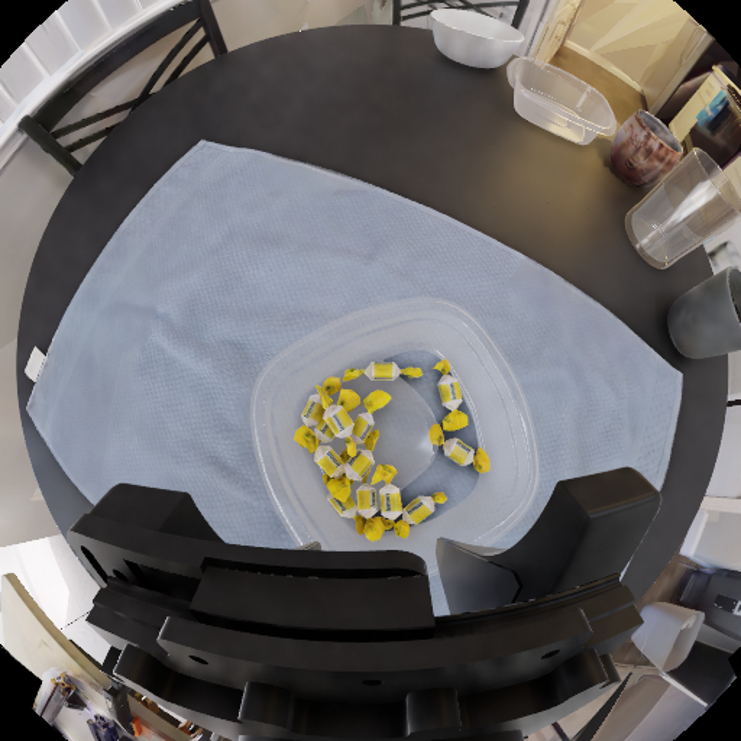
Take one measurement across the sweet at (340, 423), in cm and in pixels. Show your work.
True size ≈ 5.2 cm
Edge pixels: (315, 386), (355, 446)
Size in pixels = √((355 - 315)² + (446 - 386)²) = 72 px
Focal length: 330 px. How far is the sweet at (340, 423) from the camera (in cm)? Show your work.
Distance from the camera = focal length × true size / size in pixels = 330 × 5.2 / 72 = 23.8 cm
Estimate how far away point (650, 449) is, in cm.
24.8
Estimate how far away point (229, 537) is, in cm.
22.7
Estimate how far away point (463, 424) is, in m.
0.240
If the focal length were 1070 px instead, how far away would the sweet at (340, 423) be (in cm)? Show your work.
Distance from the camera = focal length × true size / size in pixels = 1070 × 5.2 / 72 = 77.3 cm
